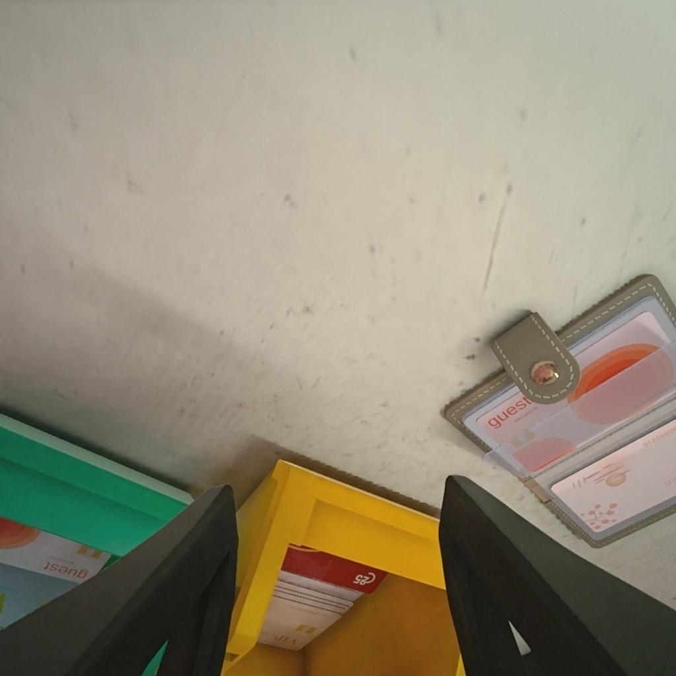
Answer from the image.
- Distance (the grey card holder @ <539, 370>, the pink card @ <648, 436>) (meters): 0.106
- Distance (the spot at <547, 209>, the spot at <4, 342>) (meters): 0.215
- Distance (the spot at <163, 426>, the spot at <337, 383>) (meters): 0.083
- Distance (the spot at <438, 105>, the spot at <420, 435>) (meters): 0.148
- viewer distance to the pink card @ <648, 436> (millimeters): 232
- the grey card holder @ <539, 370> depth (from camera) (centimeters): 17.4
